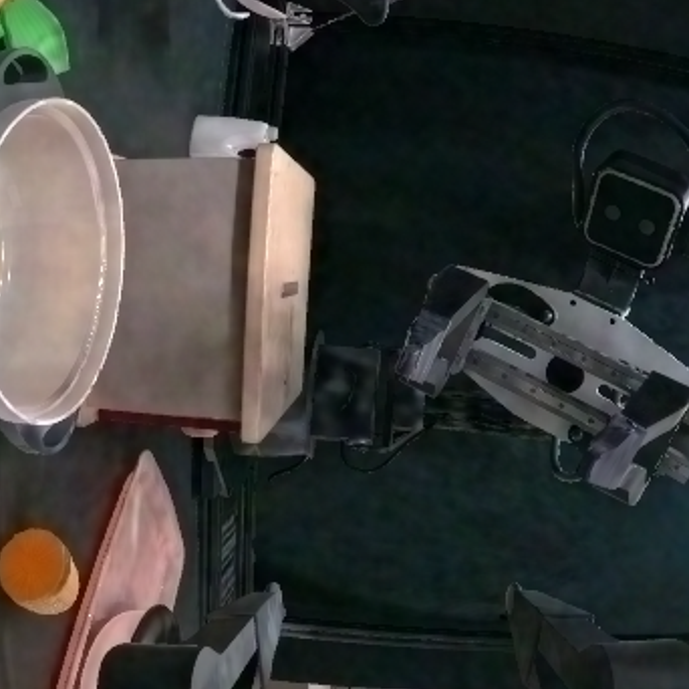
### Work out how far the round container at (39, 361) is from the camera's viewpoint. Use inches. Roughly is fine. Tell me briefly.
Looks like 10 in.

### the depth at point (33, 198) in inches? Roughly is fine. Tell me briefly.
Roughly 11 in.

### Compared with point (148, 359), is point (295, 534) closer to the camera? Yes or no?
No.

